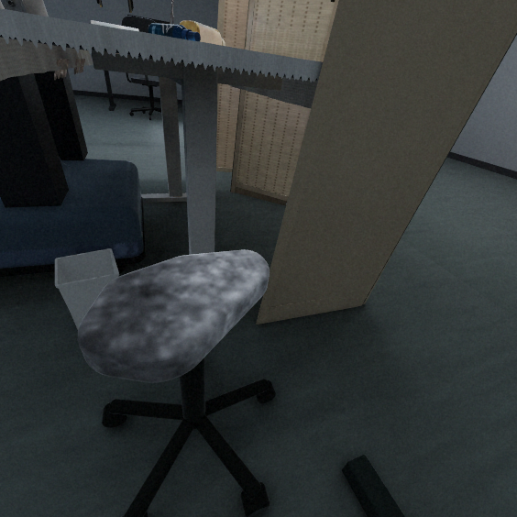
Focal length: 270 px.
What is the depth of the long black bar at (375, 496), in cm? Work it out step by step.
True size ≈ 6.5 cm
Edges: (361, 506), (387, 489)
Apparent size = √((387 − 361)² + (506 − 489)²) = 31 px
Depth = focal length × true size ÷ apparent size = 270 × 6.5 ÷ 31 = 56.6 cm
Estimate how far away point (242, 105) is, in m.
1.63
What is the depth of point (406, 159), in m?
0.70
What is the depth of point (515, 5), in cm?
55.3
